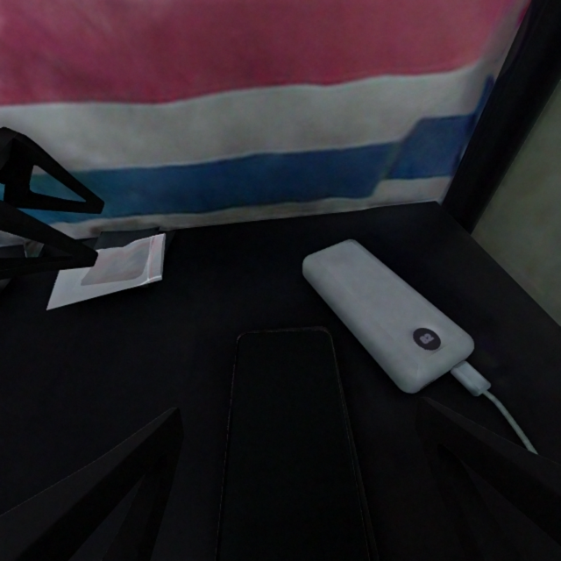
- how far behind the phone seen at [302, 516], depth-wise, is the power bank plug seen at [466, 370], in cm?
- roughly 5.3 cm
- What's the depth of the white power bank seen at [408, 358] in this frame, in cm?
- roughly 19.2 cm
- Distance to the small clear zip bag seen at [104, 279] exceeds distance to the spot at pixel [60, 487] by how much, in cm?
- roughly 22.2 cm
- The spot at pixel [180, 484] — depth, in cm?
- roughly 17.3 cm
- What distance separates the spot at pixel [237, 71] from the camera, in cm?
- roughly 21.5 cm
